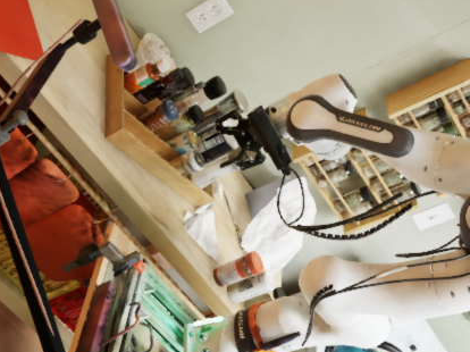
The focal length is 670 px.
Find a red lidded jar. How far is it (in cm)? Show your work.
Position in the image: (223, 277)
Edge pixels: (228, 262), (236, 282)
Apparent span = √((236 - 228)² + (282 - 262)²) = 22 px
True span ≈ 5.2 cm
Depth = focal length × true span / apparent span = 670 × 5.2 / 22 = 158.4 cm
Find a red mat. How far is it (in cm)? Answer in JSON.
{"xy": [14, 25], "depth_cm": 135.9}
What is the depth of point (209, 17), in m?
1.769
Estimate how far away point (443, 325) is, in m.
2.333
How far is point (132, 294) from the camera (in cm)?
136.5
